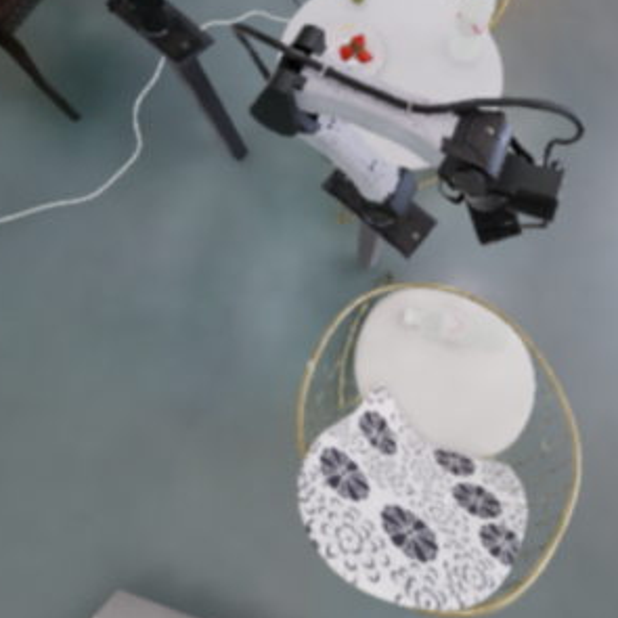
> depth from camera for the gold wire chair near (547, 552)
(Unit: m) Tell me briefly.
The gold wire chair near (547, 552) sits about 0.77 m away.
> Is the patterned cushion near (466, 541) less than 0.98 m away from where the picture was taken? (Y/N)
Y
> Find the depth of the water bottle near (432, 325). (Unit: m) Tell me briefly.
Roughly 0.95 m.
> What is the distance between the camera and the spot at pixel (531, 329) (m)? Tell me briefly.
That's 1.44 m.
> From where the camera sits, does the spot at pixel (254, 267) lie nearer than the spot at pixel (434, 545)? (Y/N)
N
> how far away is the spot at pixel (156, 254) from the camera in this shot
(Unit: m) Tell me briefly.
1.60 m.
> Depth estimate for the spot at pixel (505, 254), please. (Unit: m) Tell me briefly.
Roughly 1.46 m.
